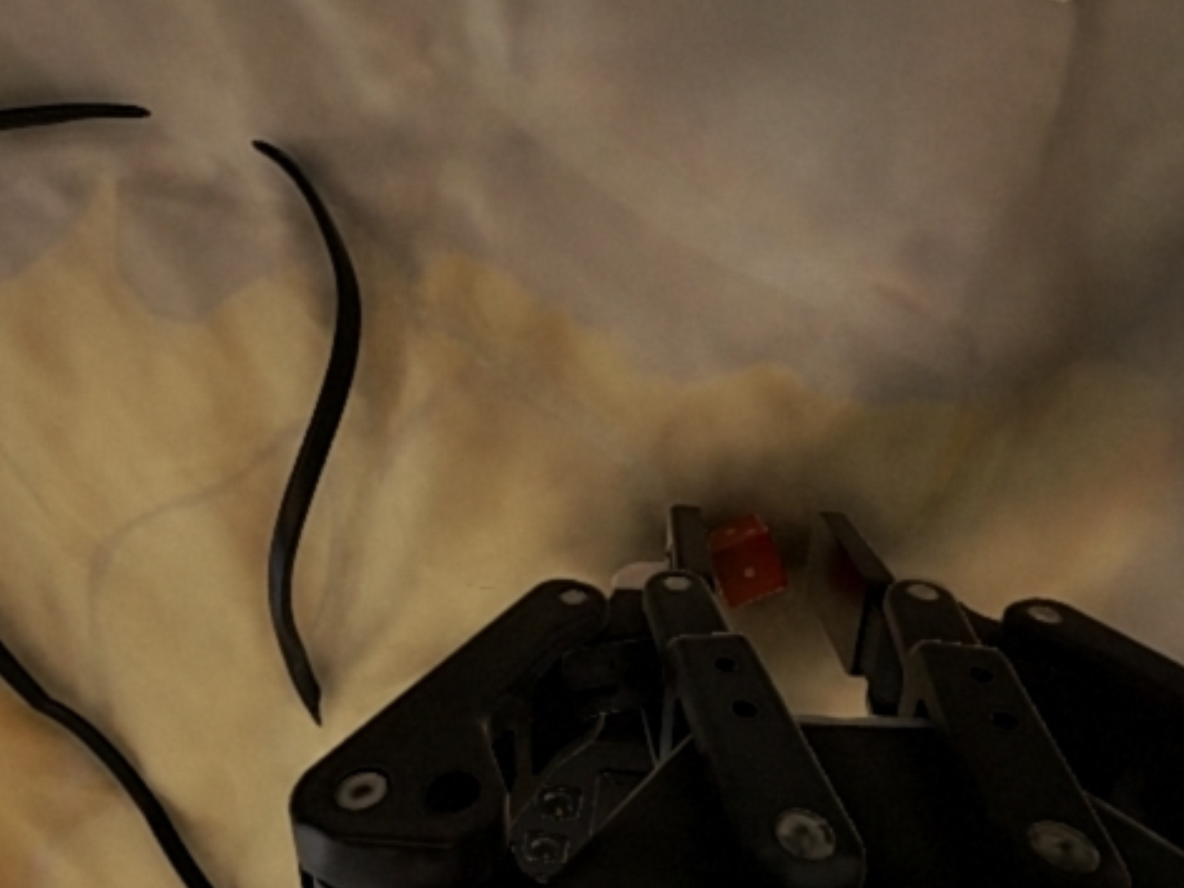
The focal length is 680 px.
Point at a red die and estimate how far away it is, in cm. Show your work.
Location: (748, 578)
Opposite edges: (729, 522), (759, 598)
Apparent span = √((759 − 729)² + (598 − 522)²) = 82 px
Physical span ≈ 2.0 cm
Distance from the camera = focal length × physical span / apparent span = 680 × 2.0 / 82 = 16.6 cm
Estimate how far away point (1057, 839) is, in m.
0.066
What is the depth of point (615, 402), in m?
0.154
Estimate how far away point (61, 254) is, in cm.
15.0
